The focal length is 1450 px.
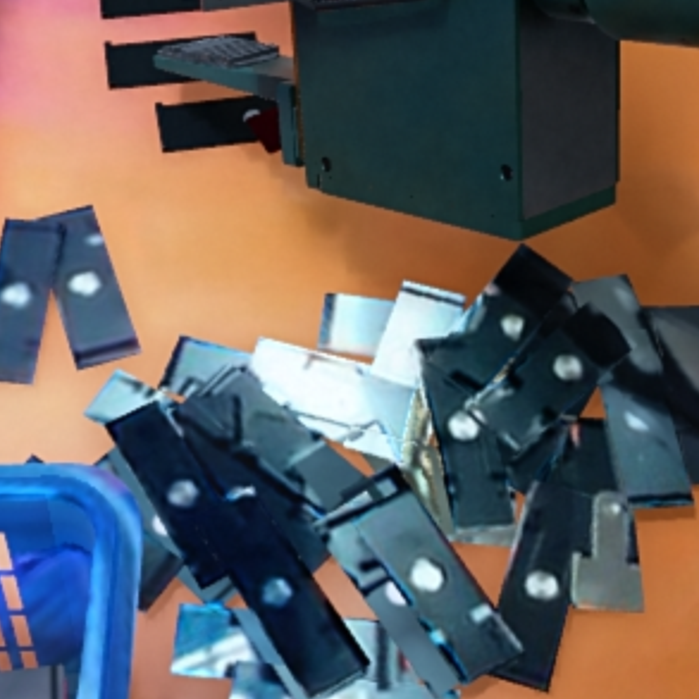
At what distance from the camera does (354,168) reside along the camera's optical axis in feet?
1.43

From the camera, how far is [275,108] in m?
0.53

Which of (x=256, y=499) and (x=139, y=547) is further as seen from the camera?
(x=256, y=499)

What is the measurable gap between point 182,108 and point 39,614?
0.21m

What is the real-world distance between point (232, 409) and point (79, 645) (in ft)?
0.30

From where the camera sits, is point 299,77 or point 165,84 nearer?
point 299,77

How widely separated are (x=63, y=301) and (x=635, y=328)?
18.9cm

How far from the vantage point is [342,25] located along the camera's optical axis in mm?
419

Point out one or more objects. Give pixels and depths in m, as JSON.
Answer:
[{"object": "black rectangular plate", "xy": [592, 337], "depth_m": 0.470}, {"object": "blue basket", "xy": [94, 592], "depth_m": 0.326}]

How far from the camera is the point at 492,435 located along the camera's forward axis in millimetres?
454

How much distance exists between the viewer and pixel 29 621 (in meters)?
0.39

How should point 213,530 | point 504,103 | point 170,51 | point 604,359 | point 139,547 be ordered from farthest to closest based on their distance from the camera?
point 170,51 → point 604,359 → point 213,530 → point 504,103 → point 139,547

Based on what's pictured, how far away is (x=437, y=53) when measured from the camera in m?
0.39

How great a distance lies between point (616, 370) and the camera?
469 mm

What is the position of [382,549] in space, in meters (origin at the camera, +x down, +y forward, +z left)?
(0.059, 0.430, -0.010)

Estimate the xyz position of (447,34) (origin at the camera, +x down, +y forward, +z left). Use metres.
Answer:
(-0.085, 0.390, -0.026)

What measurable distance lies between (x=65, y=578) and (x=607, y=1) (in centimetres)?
19.8

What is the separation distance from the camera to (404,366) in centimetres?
46.6
